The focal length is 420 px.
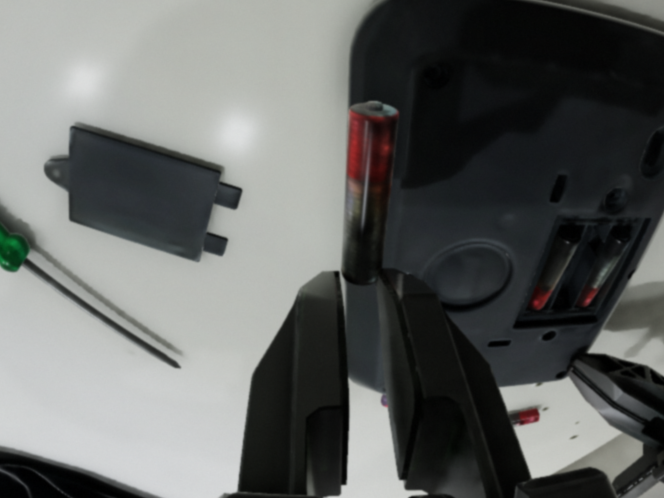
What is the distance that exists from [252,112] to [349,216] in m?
0.060

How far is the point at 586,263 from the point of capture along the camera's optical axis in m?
0.153

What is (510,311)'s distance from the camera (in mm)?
159

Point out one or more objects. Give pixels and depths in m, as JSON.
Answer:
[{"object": "grey battery cover", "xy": [127, 182], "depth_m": 0.144}]

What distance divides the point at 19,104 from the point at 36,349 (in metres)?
0.173

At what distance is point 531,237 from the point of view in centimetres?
13.4

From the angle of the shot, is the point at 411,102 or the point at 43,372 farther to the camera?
the point at 43,372

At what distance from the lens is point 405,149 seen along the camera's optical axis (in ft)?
0.377

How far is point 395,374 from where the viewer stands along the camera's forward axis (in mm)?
76

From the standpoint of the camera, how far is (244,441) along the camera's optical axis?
0.058 meters

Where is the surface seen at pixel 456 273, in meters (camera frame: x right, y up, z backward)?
(0.044, -0.009, -0.146)

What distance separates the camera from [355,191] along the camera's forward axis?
0.089 m

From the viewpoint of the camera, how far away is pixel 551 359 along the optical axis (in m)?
0.183

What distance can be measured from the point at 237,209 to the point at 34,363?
212 mm

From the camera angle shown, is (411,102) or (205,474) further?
(205,474)

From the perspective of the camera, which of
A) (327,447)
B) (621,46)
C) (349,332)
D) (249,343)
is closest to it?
(327,447)

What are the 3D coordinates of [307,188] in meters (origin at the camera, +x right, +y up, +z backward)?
(-0.009, 0.021, -0.149)

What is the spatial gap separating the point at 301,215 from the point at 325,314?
8.7 cm
